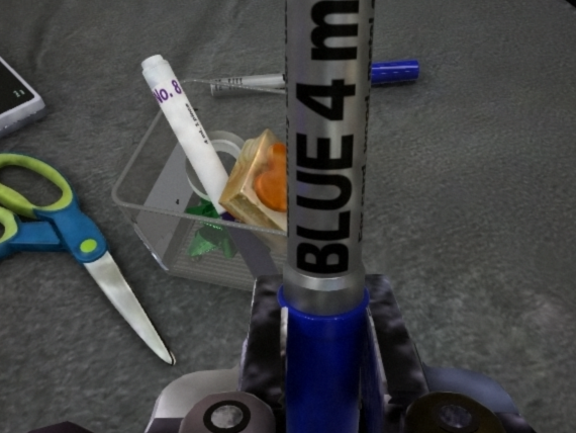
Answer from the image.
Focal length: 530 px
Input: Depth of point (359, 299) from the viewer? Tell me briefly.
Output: The camera is separated from point (359, 299) by 9.4 centimetres.
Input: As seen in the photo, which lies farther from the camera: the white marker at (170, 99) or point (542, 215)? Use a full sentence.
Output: Of the white marker at (170, 99) and point (542, 215), the one sitting further away is point (542, 215).
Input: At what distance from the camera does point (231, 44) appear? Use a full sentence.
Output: The estimated depth of point (231, 44) from the camera is 47.0 centimetres.
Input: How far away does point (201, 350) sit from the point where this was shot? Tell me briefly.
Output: Looking through the camera, point (201, 350) is about 28.8 centimetres away.
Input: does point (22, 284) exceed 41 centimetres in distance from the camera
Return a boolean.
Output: False
